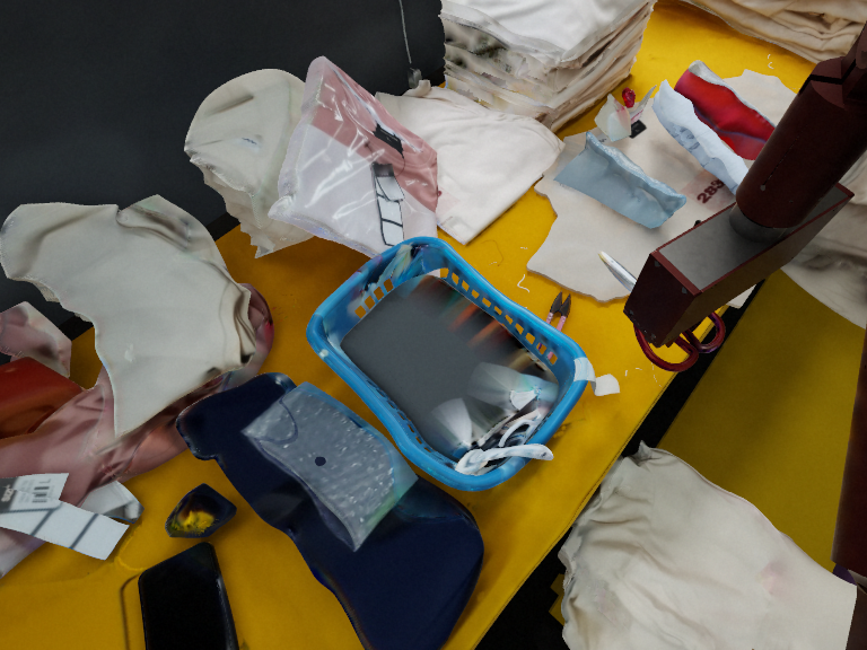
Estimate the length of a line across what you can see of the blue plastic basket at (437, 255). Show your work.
Actual span ≈ 20.6 cm
Edge pixels: (388, 430), (516, 302)
Span in pixels = √((516 − 388)² + (430 − 302)²) = 181 px
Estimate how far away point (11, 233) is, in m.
0.512
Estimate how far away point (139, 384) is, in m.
0.497
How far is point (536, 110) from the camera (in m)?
0.759
